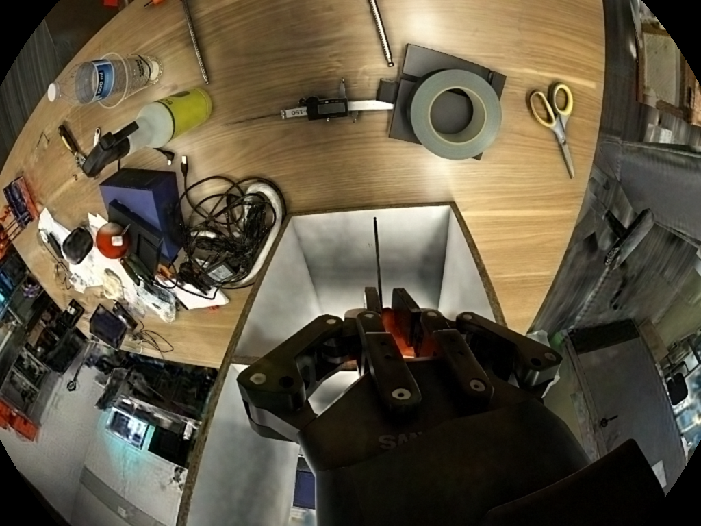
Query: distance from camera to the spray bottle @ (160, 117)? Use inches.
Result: I'd say 10.1 inches.
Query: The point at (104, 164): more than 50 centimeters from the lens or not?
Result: no
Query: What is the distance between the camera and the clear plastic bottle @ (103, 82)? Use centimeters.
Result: Its depth is about 19.7 centimeters.
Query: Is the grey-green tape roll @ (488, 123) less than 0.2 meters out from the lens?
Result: no
